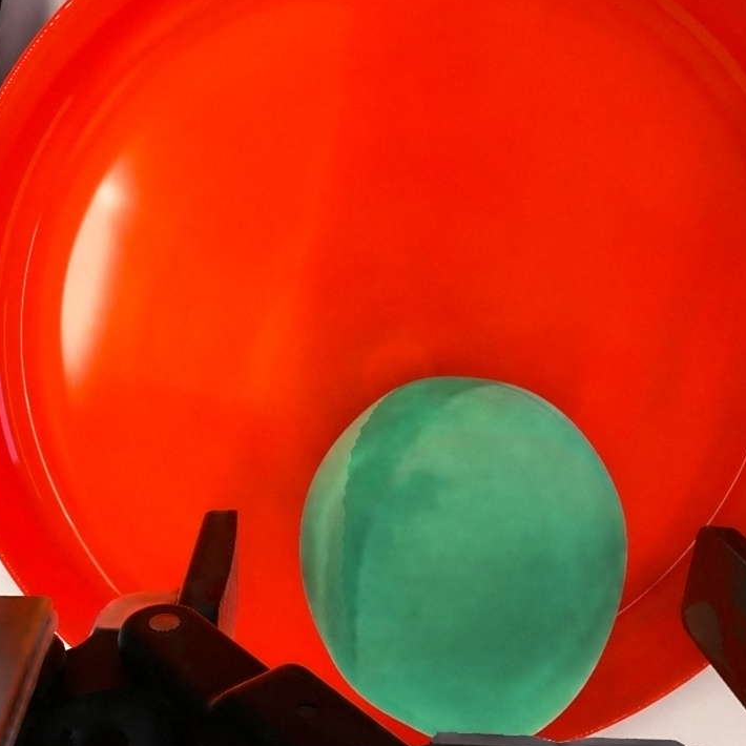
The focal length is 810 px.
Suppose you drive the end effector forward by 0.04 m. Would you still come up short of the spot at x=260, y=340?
No
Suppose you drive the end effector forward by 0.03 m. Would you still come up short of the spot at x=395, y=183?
No
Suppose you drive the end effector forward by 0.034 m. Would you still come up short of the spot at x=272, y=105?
No
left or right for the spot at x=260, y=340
Left
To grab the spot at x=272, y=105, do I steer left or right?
Left
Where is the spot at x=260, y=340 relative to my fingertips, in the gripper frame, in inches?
1.6 in to the left / 1.5 in up / 0.6 in forward
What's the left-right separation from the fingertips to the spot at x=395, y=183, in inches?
0.5 in to the left
